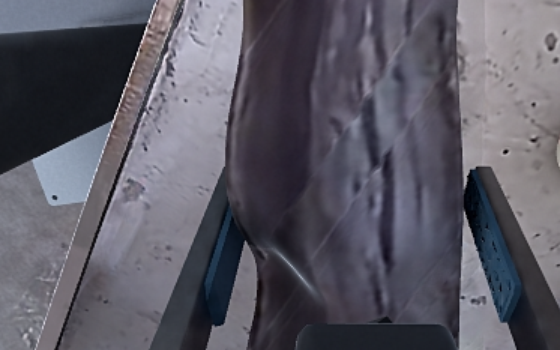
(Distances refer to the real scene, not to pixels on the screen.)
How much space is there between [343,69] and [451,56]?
0.107 ft

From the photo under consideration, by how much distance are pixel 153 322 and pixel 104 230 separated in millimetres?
89

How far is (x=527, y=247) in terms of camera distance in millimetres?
120

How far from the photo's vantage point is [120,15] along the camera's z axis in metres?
0.89

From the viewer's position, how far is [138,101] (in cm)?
31.8

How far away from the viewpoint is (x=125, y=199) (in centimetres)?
34.7

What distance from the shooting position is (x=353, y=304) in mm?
142

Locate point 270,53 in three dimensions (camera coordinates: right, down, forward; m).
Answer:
(-0.002, -0.039, 0.136)

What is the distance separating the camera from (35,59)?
0.55 meters

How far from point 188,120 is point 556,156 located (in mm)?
265

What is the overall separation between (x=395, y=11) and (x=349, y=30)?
1.4 cm

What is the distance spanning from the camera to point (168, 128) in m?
0.32

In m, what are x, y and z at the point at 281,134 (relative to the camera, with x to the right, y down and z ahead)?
(0.002, -0.013, 0.130)

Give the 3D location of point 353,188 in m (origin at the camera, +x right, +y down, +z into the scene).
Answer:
(0.024, 0.004, 0.131)

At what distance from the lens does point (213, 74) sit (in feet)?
0.98

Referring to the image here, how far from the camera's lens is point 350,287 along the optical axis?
0.14 meters
